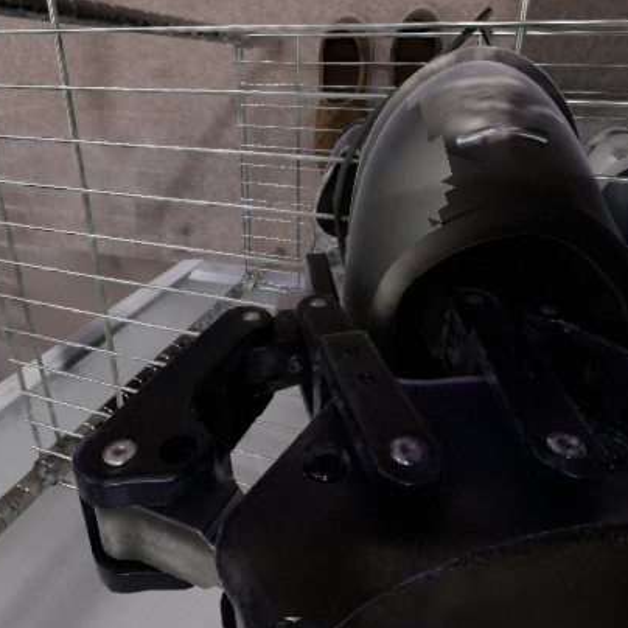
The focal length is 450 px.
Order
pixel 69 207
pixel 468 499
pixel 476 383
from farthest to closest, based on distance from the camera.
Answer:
1. pixel 69 207
2. pixel 476 383
3. pixel 468 499

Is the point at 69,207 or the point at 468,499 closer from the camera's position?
the point at 468,499

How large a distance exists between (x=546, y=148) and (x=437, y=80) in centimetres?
5.7

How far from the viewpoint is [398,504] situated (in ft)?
0.24

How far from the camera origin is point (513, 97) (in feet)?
0.39

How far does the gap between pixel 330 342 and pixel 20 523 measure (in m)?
0.48

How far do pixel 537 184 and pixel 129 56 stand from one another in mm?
939

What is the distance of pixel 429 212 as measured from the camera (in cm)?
11.9

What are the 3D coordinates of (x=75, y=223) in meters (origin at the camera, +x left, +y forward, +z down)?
(0.565, 1.031, -0.228)

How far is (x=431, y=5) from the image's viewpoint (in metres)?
0.63

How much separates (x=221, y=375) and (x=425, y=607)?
0.220ft

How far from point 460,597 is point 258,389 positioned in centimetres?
8.6

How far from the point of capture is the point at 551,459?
7.5 centimetres

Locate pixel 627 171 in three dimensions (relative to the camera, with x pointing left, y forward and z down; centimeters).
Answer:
(-36.7, 52.1, -17.5)

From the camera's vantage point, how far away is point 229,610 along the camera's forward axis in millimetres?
78

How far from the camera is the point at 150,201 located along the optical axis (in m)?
0.94

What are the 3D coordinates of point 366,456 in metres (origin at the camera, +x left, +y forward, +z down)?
(-0.008, 0.077, 0.021)

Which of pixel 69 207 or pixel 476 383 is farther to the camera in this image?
pixel 69 207

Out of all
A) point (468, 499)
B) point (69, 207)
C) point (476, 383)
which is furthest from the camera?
point (69, 207)

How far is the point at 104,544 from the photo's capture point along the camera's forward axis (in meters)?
0.08

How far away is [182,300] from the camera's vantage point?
839mm

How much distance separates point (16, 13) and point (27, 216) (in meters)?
0.93
